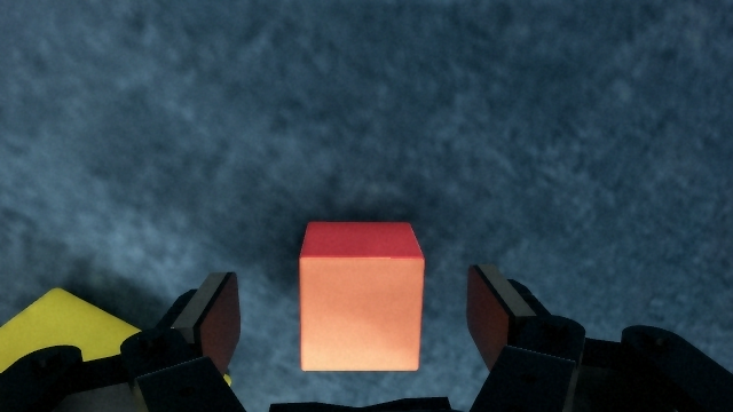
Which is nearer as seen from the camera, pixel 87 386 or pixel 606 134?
pixel 87 386

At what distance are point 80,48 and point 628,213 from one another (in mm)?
195

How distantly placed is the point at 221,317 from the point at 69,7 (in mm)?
109

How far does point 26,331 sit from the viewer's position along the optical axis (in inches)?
5.98

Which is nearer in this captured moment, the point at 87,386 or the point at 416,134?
the point at 87,386

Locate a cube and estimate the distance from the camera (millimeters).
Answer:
(367, 324), 148 millimeters

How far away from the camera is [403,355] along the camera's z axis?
151 mm

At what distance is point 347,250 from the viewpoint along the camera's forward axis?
0.15m

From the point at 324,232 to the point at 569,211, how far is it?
89mm

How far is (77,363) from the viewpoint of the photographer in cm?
9.7

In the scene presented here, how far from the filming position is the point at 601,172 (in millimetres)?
175

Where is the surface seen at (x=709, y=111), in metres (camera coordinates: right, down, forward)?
(0.119, -0.033, 0.171)

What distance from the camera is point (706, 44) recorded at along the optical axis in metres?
0.17

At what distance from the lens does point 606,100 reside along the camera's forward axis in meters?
0.17

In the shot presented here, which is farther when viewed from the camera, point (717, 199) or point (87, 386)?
point (717, 199)

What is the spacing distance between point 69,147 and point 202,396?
12.5 centimetres

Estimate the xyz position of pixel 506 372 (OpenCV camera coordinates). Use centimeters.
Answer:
(2.3, 2.8, 8.2)

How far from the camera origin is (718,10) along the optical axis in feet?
0.53
